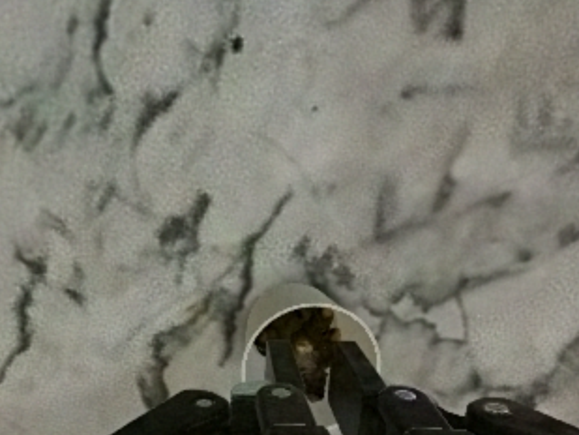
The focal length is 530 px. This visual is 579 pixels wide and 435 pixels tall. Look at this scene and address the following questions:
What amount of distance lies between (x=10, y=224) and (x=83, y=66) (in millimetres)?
69

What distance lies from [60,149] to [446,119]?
0.148m

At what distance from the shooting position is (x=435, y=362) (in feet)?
0.769

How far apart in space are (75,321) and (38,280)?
0.024 metres

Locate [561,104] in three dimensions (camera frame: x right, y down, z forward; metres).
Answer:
(0.096, -0.038, 0.227)

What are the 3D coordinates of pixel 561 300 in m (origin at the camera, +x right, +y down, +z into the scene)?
(0.107, 0.037, 0.237)

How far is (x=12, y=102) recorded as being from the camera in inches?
7.93

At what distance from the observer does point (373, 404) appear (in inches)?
5.23

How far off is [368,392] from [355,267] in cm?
9.5

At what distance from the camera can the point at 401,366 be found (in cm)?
23.3

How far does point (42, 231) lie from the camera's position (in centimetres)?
20.8

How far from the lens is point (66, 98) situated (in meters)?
0.204

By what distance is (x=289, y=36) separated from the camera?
212 mm

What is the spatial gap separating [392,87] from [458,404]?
0.135m

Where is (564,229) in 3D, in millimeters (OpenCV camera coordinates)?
(104, 8, 234)

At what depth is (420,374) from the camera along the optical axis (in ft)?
0.768

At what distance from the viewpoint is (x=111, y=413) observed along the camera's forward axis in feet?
0.721
